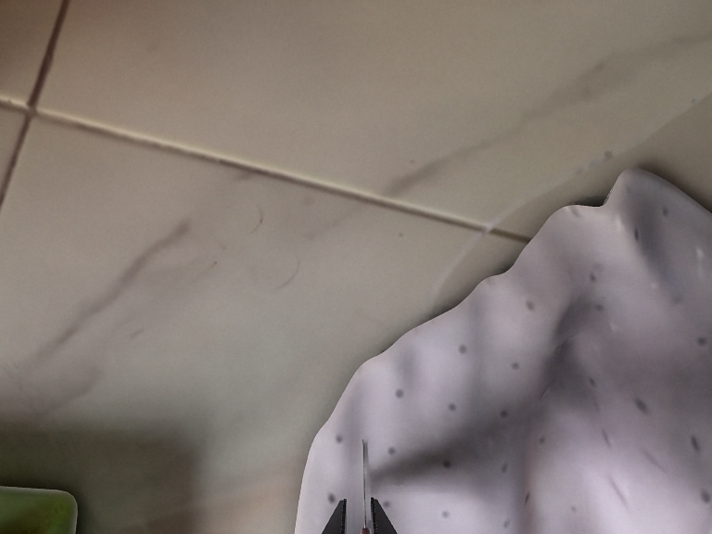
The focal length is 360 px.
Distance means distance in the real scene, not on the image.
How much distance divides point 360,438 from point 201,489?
0.238 ft

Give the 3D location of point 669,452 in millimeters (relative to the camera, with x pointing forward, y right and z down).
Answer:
(124, 108, 64)

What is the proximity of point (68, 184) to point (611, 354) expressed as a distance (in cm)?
23.7

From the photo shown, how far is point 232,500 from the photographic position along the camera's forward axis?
0.493 ft

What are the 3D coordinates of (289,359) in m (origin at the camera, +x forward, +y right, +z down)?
(0.154, -0.028, 0.039)

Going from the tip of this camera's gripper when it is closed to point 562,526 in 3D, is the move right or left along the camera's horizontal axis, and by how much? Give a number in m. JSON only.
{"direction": "right", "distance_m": 0.080}

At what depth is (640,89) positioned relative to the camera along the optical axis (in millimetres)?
160

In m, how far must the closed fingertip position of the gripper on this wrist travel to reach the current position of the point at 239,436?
0.06

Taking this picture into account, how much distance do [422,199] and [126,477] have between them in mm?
172

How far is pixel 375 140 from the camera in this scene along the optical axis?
159mm

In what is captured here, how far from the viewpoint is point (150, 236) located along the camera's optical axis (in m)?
0.16

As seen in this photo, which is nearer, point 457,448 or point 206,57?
point 457,448

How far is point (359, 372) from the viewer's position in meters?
0.14

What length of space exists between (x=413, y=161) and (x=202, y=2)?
4.73 inches

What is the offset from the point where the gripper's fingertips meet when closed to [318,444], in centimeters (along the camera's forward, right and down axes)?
(0.7, -1.5, -1.8)

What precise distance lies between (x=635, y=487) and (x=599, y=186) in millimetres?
119

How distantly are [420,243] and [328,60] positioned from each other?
92 mm

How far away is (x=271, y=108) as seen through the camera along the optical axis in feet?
0.52

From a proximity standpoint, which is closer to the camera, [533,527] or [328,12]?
[533,527]

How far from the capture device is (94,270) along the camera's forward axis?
6.13 inches

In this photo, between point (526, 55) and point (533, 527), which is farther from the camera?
point (526, 55)

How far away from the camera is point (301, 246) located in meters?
0.16

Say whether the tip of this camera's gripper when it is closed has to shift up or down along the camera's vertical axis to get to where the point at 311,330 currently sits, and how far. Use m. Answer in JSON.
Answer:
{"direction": "up", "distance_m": 0.059}

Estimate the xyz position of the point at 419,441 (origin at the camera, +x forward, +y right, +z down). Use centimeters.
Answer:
(13.8, 2.4, 6.7)

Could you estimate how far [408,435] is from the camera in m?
0.14
